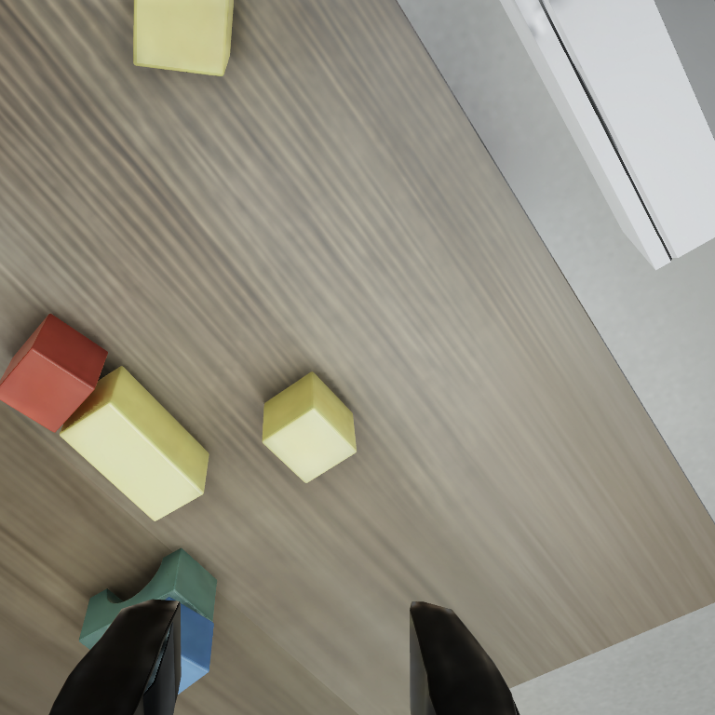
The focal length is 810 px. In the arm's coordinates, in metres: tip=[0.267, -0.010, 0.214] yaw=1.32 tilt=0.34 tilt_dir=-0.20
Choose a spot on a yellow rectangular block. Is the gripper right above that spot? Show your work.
Yellow rectangular block: pixel (149, 452)
Spot straight below the gripper: (294, 304)
Offset right in the picture ≈ -0.061 m
Offset up in the picture ≈ -0.053 m
Picture right, in the arm's axes = (cos(yaw), sin(yaw)) = (cos(1.32), sin(1.32)) = (0.248, 0.969)
Picture up, in the arm's axes = (-sin(yaw), cos(yaw)) = (-0.969, 0.248)
Move = offset right · picture right + offset up · picture up = -0.061 · (0.248, 0.969) + (-0.053) · (-0.969, 0.248) = (0.036, -0.072) m
New position = tip + move = (0.267, -0.010) + (0.036, -0.072) = (0.303, -0.082) m
Length of the move = √(0.036² + (-0.072)²) = 0.080 m
Lined up (within 0.02 m)? 0.080 ≥ 0.02, so no
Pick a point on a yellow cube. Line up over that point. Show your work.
Yellow cube: pixel (289, 423)
Spot straight below the gripper: (294, 304)
Offset right in the picture ≈ -0.003 m
Offset up in the picture ≈ -0.040 m
Picture right, in the arm's axes = (cos(yaw), sin(yaw)) = (cos(1.32), sin(1.32)) = (0.248, 0.969)
Picture up, in the arm's axes = (-sin(yaw), cos(yaw)) = (-0.969, 0.248)
Move = offset right · picture right + offset up · picture up = -0.003 · (0.248, 0.969) + (-0.040) · (-0.969, 0.248) = (0.038, -0.013) m
New position = tip + move = (0.267, -0.010) + (0.038, -0.013) = (0.305, -0.023) m
Length of the move = √(0.038² + (-0.013)²) = 0.040 m
Lined up before moving (within 0.02 m)? 0.040 ≥ 0.02, so no
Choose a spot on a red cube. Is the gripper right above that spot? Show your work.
Red cube: pixel (64, 384)
Spot straight below the gripper: (294, 304)
Offset right in the picture ≈ -0.090 m
Offset up in the picture ≈ -0.018 m
Picture right, in the arm's axes = (cos(yaw), sin(yaw)) = (cos(1.32), sin(1.32)) = (0.248, 0.969)
Picture up, in the arm's axes = (-sin(yaw), cos(yaw)) = (-0.969, 0.248)
Move = offset right · picture right + offset up · picture up = -0.090 · (0.248, 0.969) + (-0.018) · (-0.969, 0.248) = (-0.005, -0.092) m
New position = tip + move = (0.267, -0.010) + (-0.005, -0.092) = (0.262, -0.102) m
Length of the move = √((-0.005)² + (-0.092)²) = 0.092 m
Lined up (within 0.02 m)? 0.092 ≥ 0.02, so no
